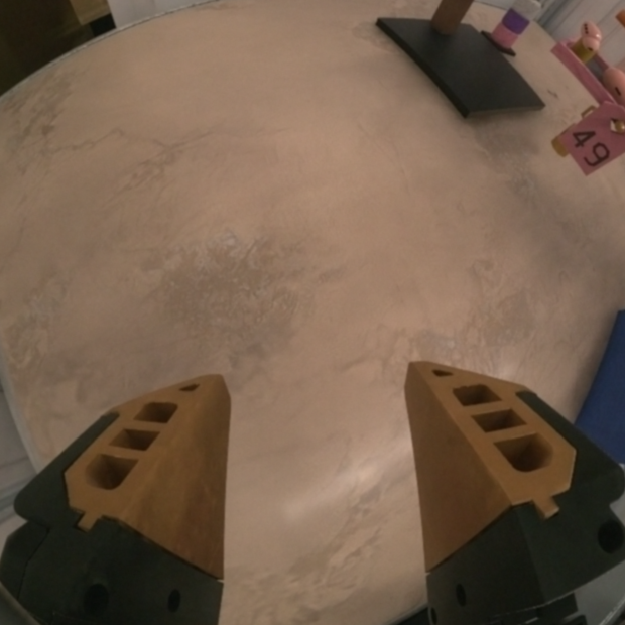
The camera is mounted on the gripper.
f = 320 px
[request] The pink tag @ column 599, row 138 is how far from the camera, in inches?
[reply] I'd say 5.2 in.
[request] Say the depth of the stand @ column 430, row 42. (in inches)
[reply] The camera is 10.8 in from the stand @ column 430, row 42.
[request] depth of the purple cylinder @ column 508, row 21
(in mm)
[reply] Its depth is about 270 mm.
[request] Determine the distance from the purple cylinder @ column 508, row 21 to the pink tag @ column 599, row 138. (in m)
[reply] I get 0.364 m.
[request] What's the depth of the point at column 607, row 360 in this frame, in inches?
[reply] 9.7 in, roughly.
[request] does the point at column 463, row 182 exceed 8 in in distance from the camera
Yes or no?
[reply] yes
